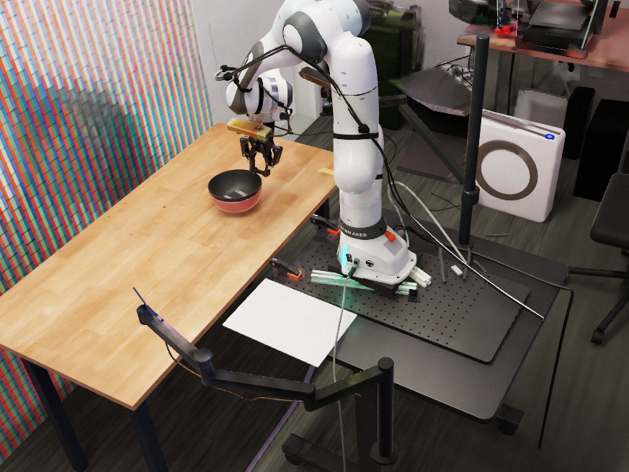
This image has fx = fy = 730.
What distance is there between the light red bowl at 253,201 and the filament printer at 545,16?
About 1.66 meters.

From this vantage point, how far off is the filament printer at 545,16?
Approximately 3.12 meters.

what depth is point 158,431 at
Close to 2.60 meters.

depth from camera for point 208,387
About 2.74 meters.

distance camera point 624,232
That's 2.58 meters.

